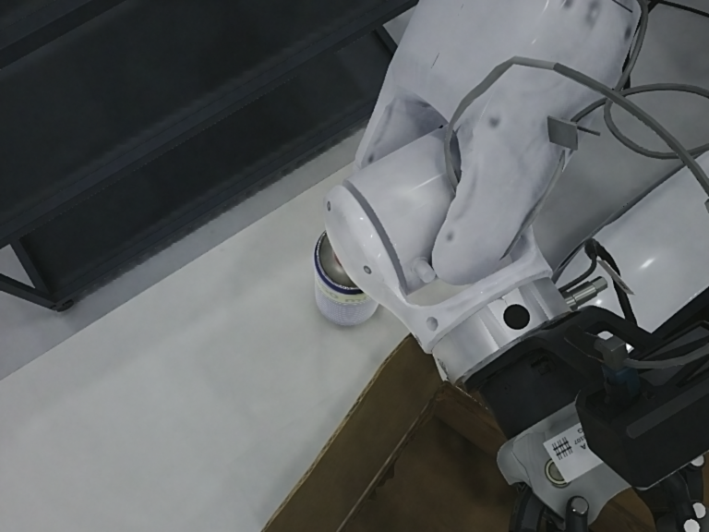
> From where this photo was taken, how far away is pixel (12, 82)? Use a full sentence.
Measured from the camera, pixel (12, 82) is 101 cm away.
> Looking at this photo, is pixel (353, 297) or pixel (659, 219) farther from where the picture was taken? Use a full sentence.
Seen from the camera, of pixel (353, 297) and pixel (659, 219) the further one is pixel (659, 219).
> Need depth of pixel (698, 184) from the camera. Use a full sentence.
From the lens, pixel (698, 184) is about 106 cm away.
> closest to cam between pixel (73, 365) and pixel (606, 1)? Use a full sentence.
In this photo, of pixel (73, 365) and pixel (606, 1), the one closer to the camera is pixel (606, 1).
> Camera-to-pixel (261, 257) range? Use a full sentence.
In camera coordinates, pixel (261, 257) has a depth of 76 cm.
> Pixel (261, 257) and pixel (353, 297): distance? Use a full sentence.
In the real scene, pixel (261, 257) and pixel (353, 297) are separated by 18 cm, point to point.
> Tell me the distance between pixel (73, 365) and pixel (606, 1). Use a full sentence.
Between pixel (73, 365) and pixel (606, 1), the distance is 60 cm.
